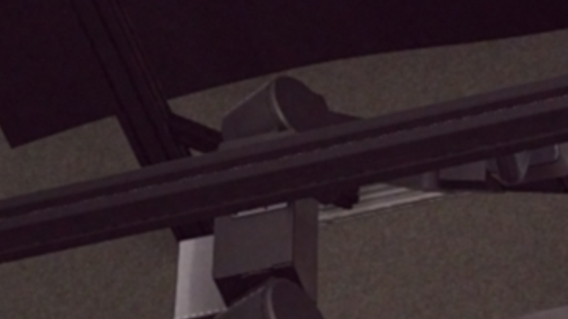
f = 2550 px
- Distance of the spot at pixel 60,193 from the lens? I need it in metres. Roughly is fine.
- About 2.2m.
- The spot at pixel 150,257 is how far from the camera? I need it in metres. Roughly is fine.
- About 5.1m.
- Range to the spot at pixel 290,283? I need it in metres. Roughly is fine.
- About 3.3m.
